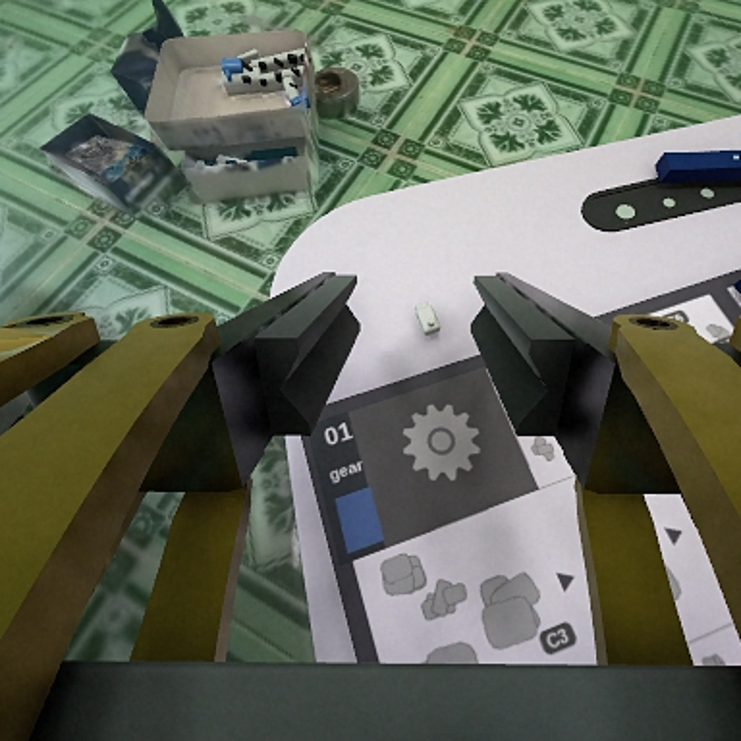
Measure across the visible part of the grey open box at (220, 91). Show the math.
Physical span ≈ 21.2 cm
Opposite edges: (148, 96), (314, 85)
Apparent span = sqrt((314 - 148)^2 + (96 - 85)^2) = 166 px
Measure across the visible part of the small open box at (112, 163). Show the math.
Physical span ≈ 10.1 cm
Opposite edges: (94, 193), (131, 132)
Apparent span = sqrt((131 - 94)^2 + (193 - 132)^2) = 71 px
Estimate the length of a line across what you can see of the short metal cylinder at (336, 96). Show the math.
Physical span ≈ 8.7 cm
Opposite edges: (336, 68), (336, 119)
Apparent span = 119 - 68 = 51 px
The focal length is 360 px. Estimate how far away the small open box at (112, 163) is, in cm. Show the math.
Depth = focal length * physical span / apparent span = 360 * 10.1 / 71 = 51.2 cm
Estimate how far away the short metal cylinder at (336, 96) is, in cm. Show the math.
Depth = focal length * physical span / apparent span = 360 * 8.7 / 51 = 61.4 cm
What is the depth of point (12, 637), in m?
0.01
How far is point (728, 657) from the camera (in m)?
0.11
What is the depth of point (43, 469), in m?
0.02
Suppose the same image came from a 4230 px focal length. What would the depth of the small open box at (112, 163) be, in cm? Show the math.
Depth = focal length * physical span / apparent span = 4230 * 10.1 / 71 = 601.7 cm
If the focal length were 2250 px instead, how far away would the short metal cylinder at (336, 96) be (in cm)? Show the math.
Depth = focal length * physical span / apparent span = 2250 * 8.7 / 51 = 383.8 cm
